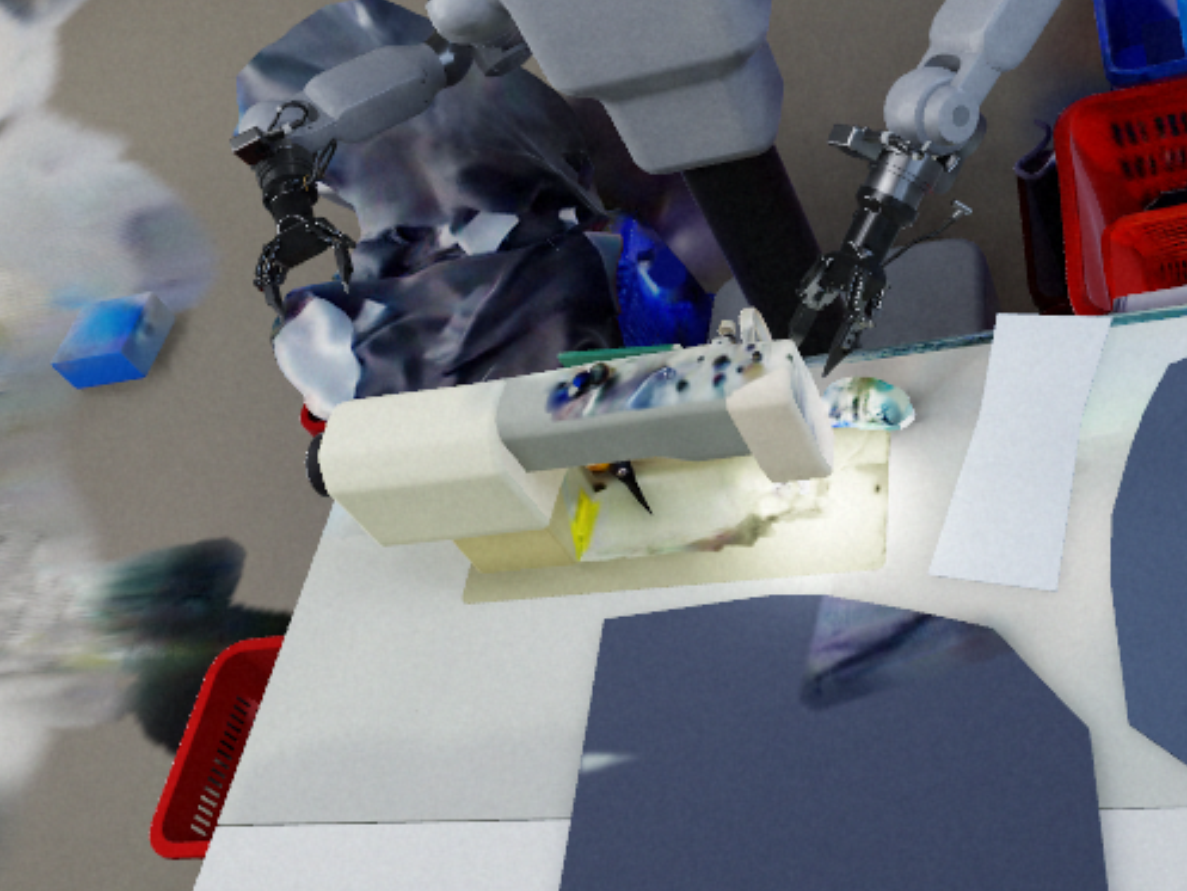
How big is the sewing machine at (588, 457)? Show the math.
Physical span ~ 59.9 cm
Edge pixels: (324, 480), (890, 432)
Span in the image = sqrt((890 - 324)**2 + (480 - 432)**2) = 568 px
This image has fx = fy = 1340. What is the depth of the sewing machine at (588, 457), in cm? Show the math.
Depth = focal length * physical span / span in the image = 1340 * 59.9 / 568 = 141.3 cm
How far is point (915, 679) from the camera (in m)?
1.222
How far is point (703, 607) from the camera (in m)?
1.359
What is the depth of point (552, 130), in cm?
245.8
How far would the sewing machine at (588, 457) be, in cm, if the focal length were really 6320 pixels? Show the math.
Depth = focal length * physical span / span in the image = 6320 * 59.9 / 568 = 666.5 cm
